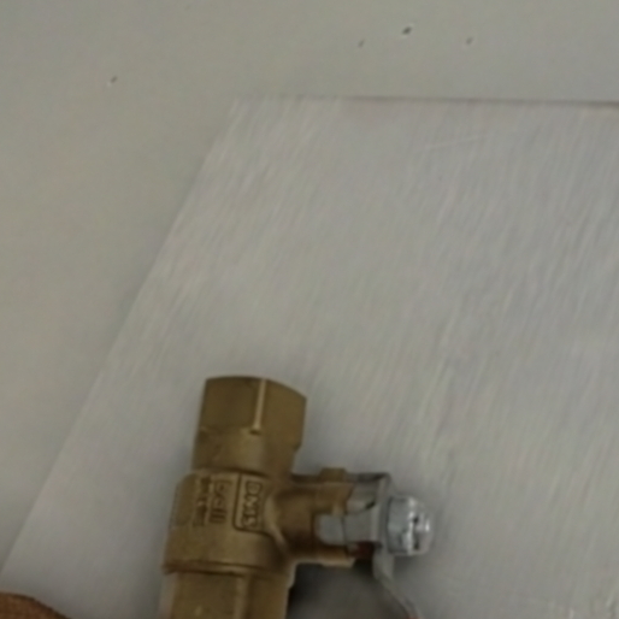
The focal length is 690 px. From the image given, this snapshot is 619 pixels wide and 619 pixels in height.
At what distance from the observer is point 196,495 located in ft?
0.478

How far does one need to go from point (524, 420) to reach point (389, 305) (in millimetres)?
48

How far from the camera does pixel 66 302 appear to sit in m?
0.253

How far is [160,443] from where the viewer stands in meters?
0.194

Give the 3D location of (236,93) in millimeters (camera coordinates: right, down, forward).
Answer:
(-25, -76, 266)

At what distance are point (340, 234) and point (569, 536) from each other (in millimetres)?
104

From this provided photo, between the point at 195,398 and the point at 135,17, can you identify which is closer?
the point at 195,398

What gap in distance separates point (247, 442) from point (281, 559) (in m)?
0.026

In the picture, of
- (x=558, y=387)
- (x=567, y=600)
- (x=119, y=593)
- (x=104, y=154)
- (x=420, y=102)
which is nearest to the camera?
(x=567, y=600)

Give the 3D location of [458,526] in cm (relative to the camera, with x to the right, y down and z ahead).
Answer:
(3.3, 4.9, 14.9)

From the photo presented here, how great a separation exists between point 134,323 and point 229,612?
0.358ft

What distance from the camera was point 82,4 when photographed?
1.111ft

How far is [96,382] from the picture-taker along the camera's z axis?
0.215 meters

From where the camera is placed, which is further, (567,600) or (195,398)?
(195,398)

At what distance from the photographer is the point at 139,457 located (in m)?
0.195

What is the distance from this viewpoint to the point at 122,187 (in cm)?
26.9

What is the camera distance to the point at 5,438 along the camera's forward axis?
0.235 metres

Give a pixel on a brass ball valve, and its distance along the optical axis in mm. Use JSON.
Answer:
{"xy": [247, 510], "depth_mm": 143}
